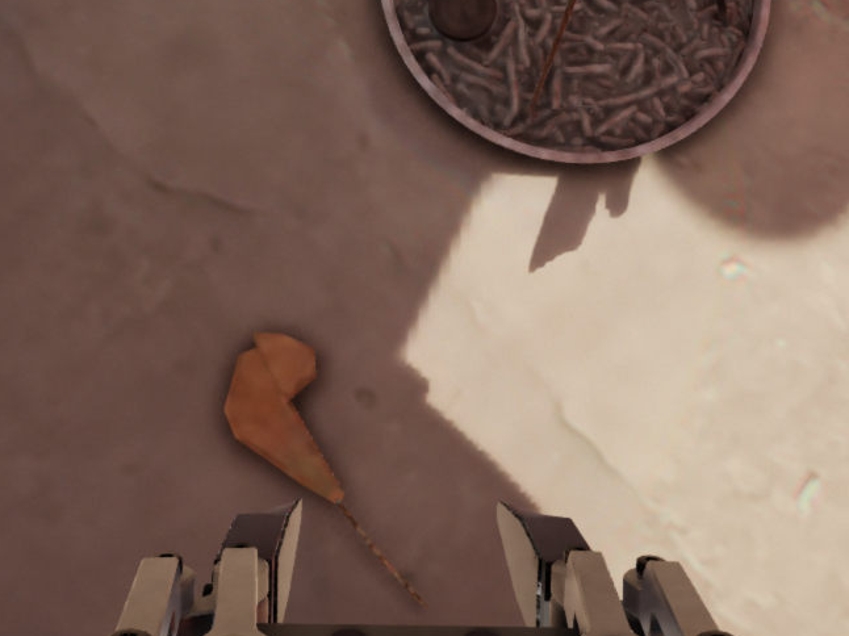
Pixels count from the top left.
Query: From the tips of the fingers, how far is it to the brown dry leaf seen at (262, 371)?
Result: approximately 0.120 m
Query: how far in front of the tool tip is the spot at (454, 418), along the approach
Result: approximately 0.107 m
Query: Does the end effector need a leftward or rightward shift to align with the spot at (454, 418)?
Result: right
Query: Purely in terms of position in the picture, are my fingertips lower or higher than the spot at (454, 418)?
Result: lower
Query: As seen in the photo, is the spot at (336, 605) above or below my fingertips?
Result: below
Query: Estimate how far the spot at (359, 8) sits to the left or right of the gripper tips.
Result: left: 0.012 m
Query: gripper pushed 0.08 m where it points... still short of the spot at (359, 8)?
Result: yes
